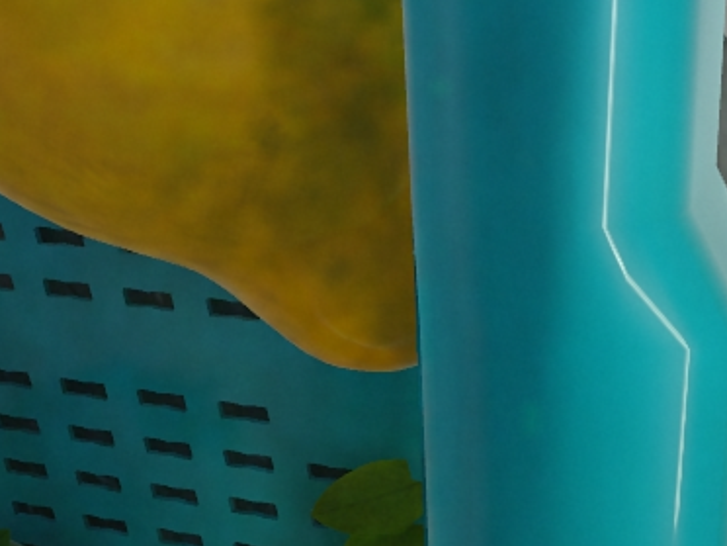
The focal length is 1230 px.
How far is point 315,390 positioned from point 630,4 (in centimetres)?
14.7

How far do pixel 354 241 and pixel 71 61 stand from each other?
3.8cm

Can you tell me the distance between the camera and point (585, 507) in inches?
2.40

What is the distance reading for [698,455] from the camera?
0.194 feet

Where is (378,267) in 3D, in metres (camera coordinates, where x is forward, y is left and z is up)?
(0.144, -0.002, 0.001)

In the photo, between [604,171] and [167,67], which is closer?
[604,171]

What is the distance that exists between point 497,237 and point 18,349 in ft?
0.566

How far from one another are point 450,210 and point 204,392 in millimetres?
150

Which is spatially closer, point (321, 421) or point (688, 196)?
point (688, 196)

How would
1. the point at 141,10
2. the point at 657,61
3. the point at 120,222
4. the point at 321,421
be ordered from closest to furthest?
1. the point at 657,61
2. the point at 141,10
3. the point at 120,222
4. the point at 321,421

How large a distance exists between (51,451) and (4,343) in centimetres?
2.1

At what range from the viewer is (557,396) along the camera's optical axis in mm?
59

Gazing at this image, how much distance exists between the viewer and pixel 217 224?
13.4 centimetres

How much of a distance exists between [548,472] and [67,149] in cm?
7.6

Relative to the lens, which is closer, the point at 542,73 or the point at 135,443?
the point at 542,73

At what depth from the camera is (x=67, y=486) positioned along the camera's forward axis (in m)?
0.224

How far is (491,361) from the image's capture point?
0.197ft

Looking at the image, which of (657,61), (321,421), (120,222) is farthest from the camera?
(321,421)

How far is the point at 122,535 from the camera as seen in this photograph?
22.3 cm

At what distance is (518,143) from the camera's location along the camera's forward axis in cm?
5.6

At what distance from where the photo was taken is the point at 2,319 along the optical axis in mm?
216

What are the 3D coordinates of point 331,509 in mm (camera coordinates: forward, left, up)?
(196, 5, -38)

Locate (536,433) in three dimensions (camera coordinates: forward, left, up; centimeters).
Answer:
(6.0, -0.9, -0.8)
